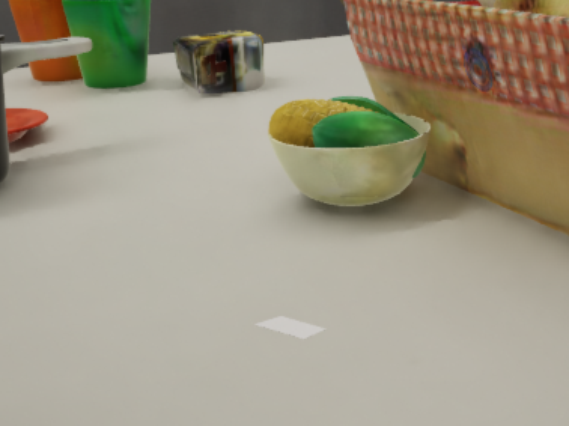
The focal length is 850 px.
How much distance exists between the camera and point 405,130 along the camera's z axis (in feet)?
1.377

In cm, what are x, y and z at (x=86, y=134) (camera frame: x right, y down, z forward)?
(-13.7, -5.6, 61.6)

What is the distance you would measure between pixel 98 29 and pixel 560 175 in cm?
51.9

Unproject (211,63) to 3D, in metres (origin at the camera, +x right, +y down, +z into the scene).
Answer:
(-0.061, -0.127, 0.728)

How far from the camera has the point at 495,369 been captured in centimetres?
26.4

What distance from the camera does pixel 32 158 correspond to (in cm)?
55.7

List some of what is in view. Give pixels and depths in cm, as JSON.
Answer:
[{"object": "small bowl", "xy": [330, 178], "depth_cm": 40.4}, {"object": "small rounded block", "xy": [226, 66], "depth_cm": 73.4}]

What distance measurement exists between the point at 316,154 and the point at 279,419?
172mm

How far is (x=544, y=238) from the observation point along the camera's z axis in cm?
36.8

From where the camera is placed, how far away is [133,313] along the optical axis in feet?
1.065

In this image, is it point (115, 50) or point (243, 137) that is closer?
point (243, 137)

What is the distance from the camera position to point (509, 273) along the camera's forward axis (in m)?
0.335

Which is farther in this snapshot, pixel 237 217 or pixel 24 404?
pixel 237 217

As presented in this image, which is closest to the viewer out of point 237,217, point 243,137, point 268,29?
point 237,217

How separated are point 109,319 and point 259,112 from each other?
36.3 cm

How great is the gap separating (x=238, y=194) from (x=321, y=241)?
0.088 metres

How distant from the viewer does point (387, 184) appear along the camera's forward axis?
0.408m

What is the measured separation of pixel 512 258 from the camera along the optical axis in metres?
0.350
